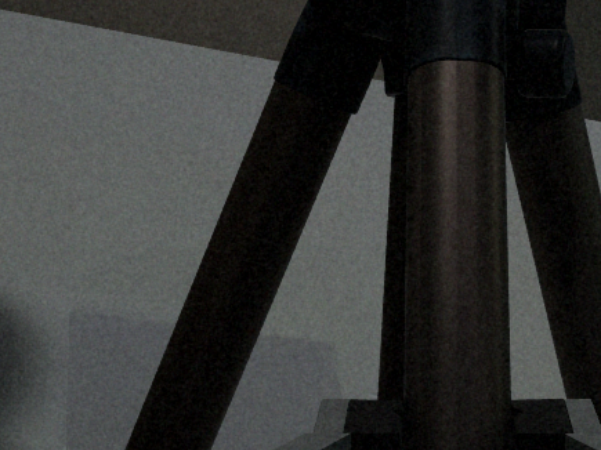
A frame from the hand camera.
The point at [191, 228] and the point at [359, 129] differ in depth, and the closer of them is the point at [191, 228].
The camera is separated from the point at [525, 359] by 71 cm.
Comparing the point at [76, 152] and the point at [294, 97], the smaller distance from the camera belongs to the point at [294, 97].
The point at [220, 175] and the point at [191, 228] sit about 7 cm from each other.
